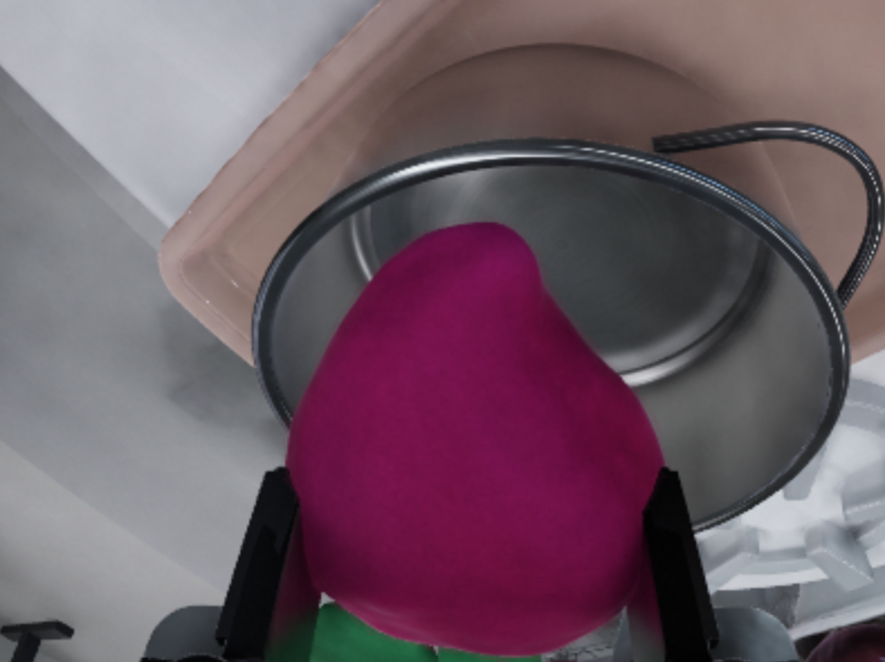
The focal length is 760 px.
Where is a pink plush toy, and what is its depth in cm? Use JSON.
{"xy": [441, 584], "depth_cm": 10.0}
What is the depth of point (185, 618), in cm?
9.4
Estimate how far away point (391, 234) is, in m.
0.194
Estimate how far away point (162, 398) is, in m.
1.087
